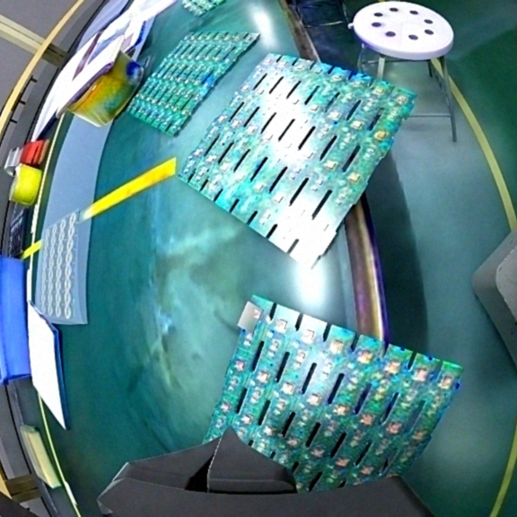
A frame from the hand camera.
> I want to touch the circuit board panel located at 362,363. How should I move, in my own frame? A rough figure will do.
7 cm to the right; 4 cm up; 1 cm forward.
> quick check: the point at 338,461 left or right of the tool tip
Right.
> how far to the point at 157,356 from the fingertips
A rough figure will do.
10 cm.
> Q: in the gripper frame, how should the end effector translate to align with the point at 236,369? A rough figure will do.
0 cm to the right; 3 cm up.
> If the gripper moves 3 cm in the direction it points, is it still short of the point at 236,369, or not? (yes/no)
Yes.
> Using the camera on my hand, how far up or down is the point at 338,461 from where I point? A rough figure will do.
3 cm down.
